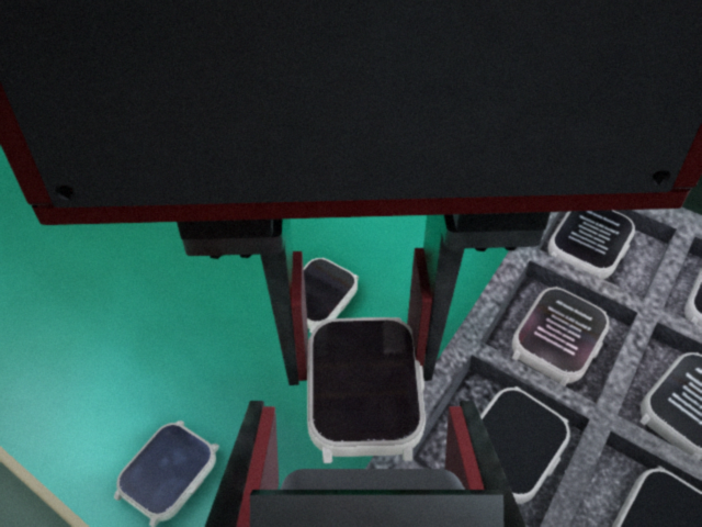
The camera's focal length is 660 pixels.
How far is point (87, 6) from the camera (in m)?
0.123
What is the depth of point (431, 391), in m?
0.313
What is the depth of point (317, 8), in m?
0.125
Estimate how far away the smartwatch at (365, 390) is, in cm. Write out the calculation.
True size ≈ 4.8 cm
Edges: (363, 317), (367, 455)
Size in the image = √((367 − 363)² + (455 − 317)²) = 138 px
Depth = focal length × true size / size in the image = 660 × 4.8 / 138 = 23.0 cm
